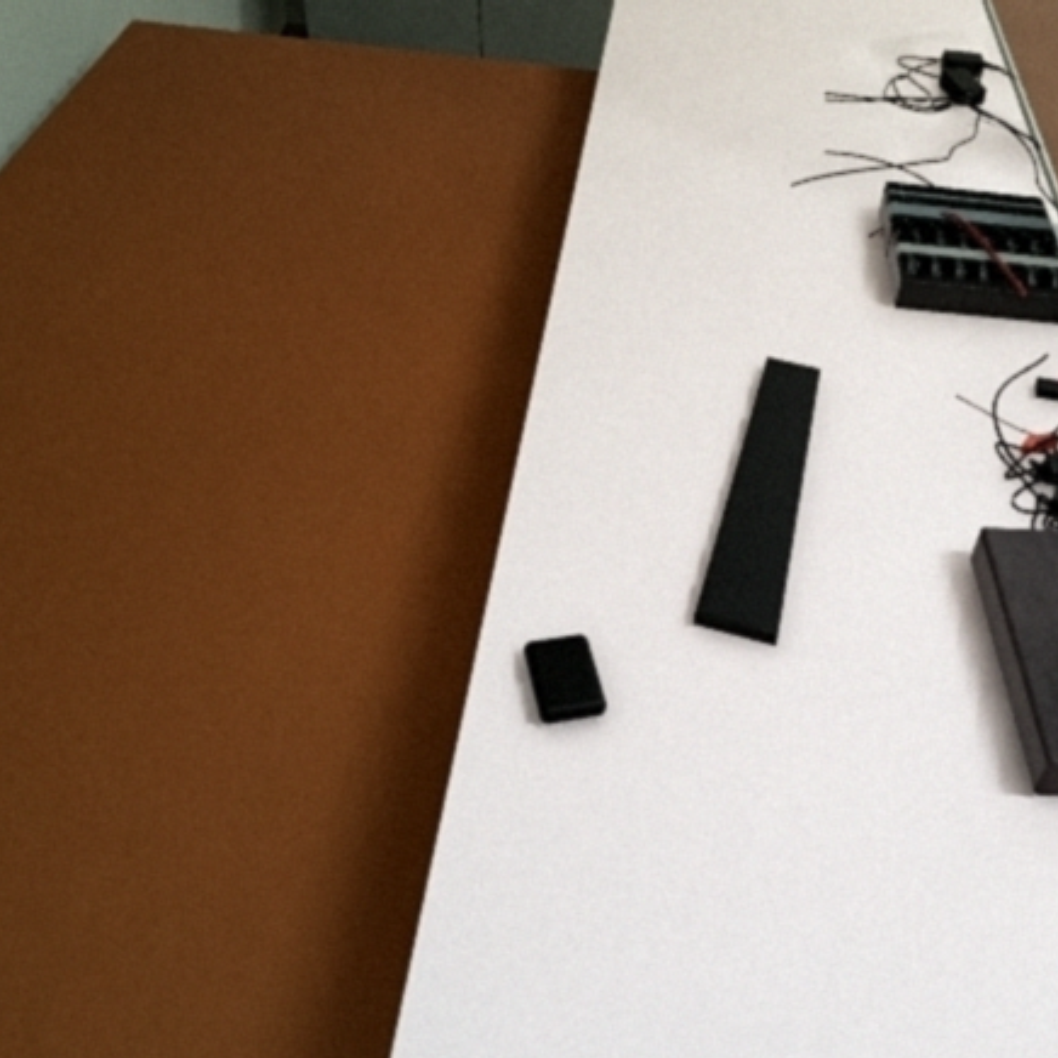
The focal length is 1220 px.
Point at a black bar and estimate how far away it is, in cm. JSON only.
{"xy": [765, 476], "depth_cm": 131.3}
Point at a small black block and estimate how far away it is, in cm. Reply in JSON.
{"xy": [578, 680], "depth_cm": 108.5}
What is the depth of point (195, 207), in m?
1.819
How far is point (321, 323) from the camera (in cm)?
164.8
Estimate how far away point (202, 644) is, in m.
1.242
